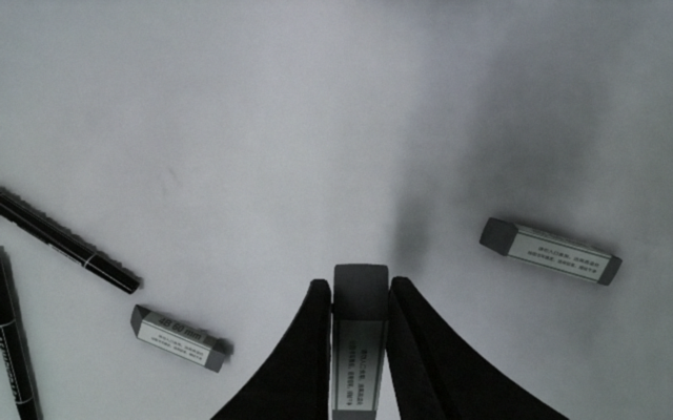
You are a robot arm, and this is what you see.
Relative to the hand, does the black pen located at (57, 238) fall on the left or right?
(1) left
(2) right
1

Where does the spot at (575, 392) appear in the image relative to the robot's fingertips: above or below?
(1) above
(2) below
2

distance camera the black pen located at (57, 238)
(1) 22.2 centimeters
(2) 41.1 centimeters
1

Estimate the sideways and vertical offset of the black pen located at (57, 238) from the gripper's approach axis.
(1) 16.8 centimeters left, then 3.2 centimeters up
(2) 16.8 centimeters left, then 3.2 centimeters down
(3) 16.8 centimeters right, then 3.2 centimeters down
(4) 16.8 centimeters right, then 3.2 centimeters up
2

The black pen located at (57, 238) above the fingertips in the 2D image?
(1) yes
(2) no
1

